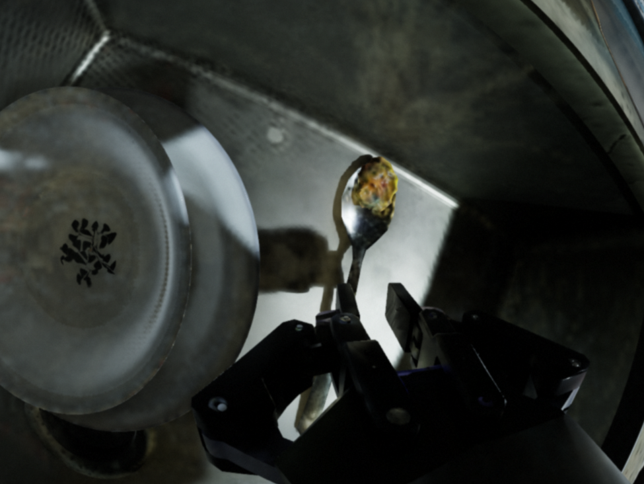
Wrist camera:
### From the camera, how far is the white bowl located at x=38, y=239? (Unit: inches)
around 5.4 in

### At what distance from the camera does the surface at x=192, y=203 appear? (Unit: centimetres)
around 15.9 cm

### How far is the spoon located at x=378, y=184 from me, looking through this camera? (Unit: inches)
around 7.8 in

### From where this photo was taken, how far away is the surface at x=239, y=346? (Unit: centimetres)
around 13.9 cm

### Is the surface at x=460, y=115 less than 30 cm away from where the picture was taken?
yes

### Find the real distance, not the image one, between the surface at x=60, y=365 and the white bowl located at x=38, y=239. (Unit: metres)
around 0.080 m

